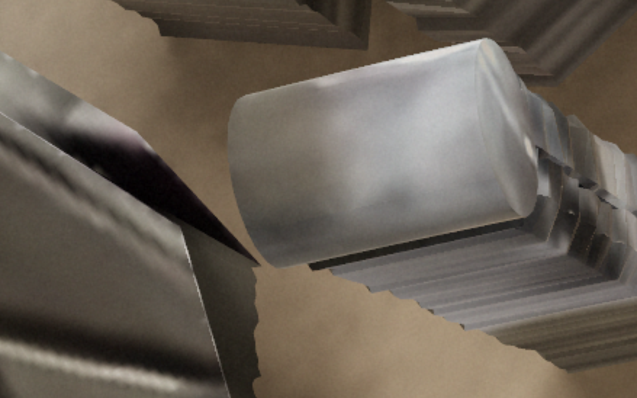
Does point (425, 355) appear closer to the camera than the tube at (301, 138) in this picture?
no
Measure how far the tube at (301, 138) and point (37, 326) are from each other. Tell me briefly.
My estimate is 0.106 m.
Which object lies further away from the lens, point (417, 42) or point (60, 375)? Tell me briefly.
Point (417, 42) lies farther out.
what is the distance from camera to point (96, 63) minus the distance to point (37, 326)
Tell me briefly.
Something like 0.131 m.
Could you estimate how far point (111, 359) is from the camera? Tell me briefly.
Maybe 0.534 m.
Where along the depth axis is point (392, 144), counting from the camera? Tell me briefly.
Approximately 0.441 m.
